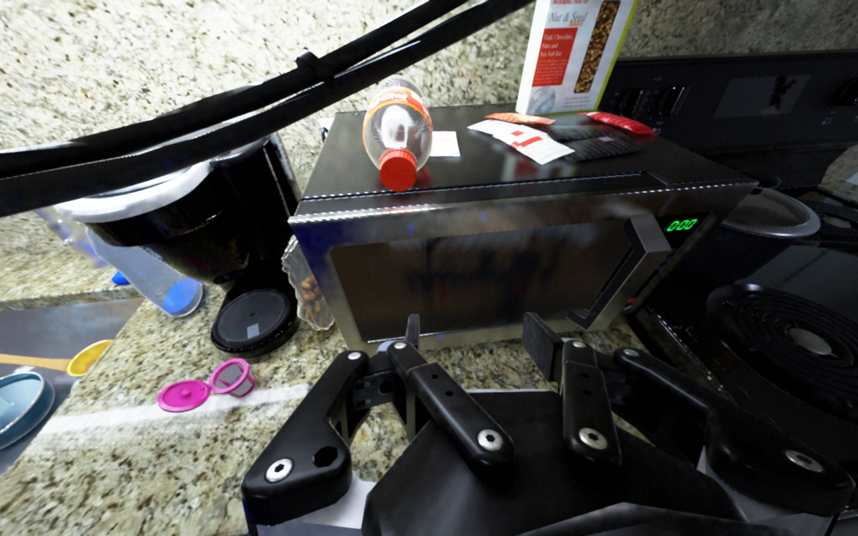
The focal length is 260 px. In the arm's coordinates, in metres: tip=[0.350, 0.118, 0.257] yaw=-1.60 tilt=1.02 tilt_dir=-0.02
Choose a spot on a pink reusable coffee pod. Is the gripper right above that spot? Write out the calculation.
Pink reusable coffee pod: pixel (188, 394)
Where the gripper would land: (450, 436)
Offset right in the picture: about -0.345 m
Offset up in the picture: about 0.038 m
Picture right, in the arm's axes = (cos(yaw), sin(yaw)) = (cos(-1.60), sin(-1.60)) = (-0.029, -1.000)
Picture up, in the arm's axes = (-sin(yaw), cos(yaw)) = (1.000, -0.029)
Move = offset right * picture right + offset up * picture up = -0.345 * (-0.029, -1.000) + 0.038 * (1.000, -0.029) = (0.048, 0.344) m
Target = tip + move = (0.350, 0.118) + (0.048, 0.344) = (0.398, 0.462) m
Distance to move = sqrt(0.048^2 + 0.344^2) = 0.347 m
Lined up (within 0.02 m)? 0.347 >= 0.02, so no
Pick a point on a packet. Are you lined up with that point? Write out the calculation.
Packet: pixel (591, 133)
Where the gripper would land: (450, 436)
Offset right in the picture: about 0.204 m
Offset up in the picture: about 0.296 m
Picture right, in the arm's axes = (cos(yaw), sin(yaw)) = (cos(-1.60), sin(-1.60)) = (-0.029, -1.000)
Picture up, in the arm's axes = (-sin(yaw), cos(yaw)) = (1.000, -0.029)
Move = offset right * picture right + offset up * picture up = 0.204 * (-0.029, -1.000) + 0.296 * (1.000, -0.029) = (0.290, -0.213) m
Target = tip + move = (0.350, 0.118) + (0.290, -0.213) = (0.640, -0.095) m
Distance to move = sqrt(0.290^2 + (-0.213)^2) = 0.360 m
Lined up (within 0.02 m)? 0.360 >= 0.02, so no
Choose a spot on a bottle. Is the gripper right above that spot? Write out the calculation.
Bottle: pixel (395, 103)
Where the gripper would land: (450, 436)
Offset right in the picture: about -0.053 m
Offset up in the picture: about 0.188 m
Picture right, in the arm's axes = (cos(yaw), sin(yaw)) = (cos(-1.60), sin(-1.60)) = (-0.029, -1.000)
Picture up, in the arm's axes = (-sin(yaw), cos(yaw)) = (1.000, -0.029)
Move = offset right * picture right + offset up * picture up = -0.053 * (-0.029, -1.000) + 0.188 * (1.000, -0.029) = (0.190, 0.048) m
Target = tip + move = (0.350, 0.118) + (0.190, 0.048) = (0.540, 0.166) m
Distance to move = sqrt(0.190^2 + 0.048^2) = 0.196 m
Lined up (within 0.02 m)? 0.196 >= 0.02, so no
